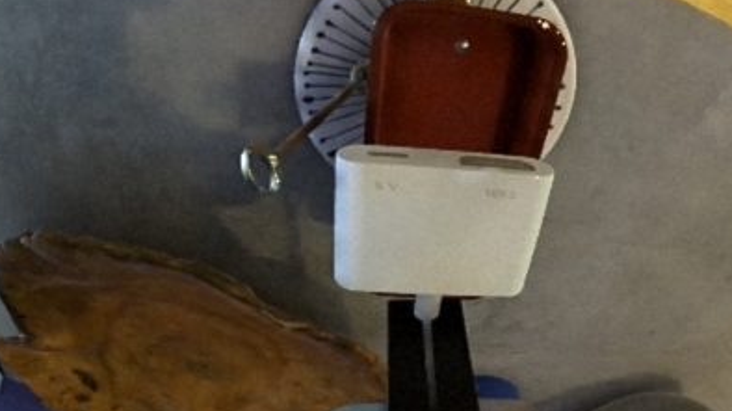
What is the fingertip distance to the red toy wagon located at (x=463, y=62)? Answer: around 74 millimeters
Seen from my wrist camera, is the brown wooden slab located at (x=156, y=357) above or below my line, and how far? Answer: down 146 millimeters
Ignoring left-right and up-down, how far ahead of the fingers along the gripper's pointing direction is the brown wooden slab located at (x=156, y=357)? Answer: around 108 millimeters
